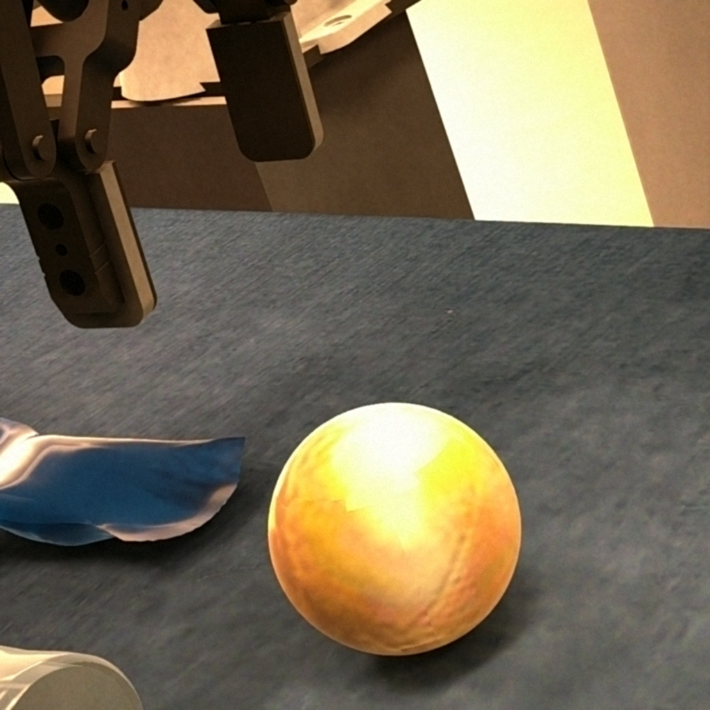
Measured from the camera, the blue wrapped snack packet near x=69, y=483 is 645 mm away.
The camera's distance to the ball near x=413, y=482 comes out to 494 mm.
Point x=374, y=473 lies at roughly 495 mm from the camera.
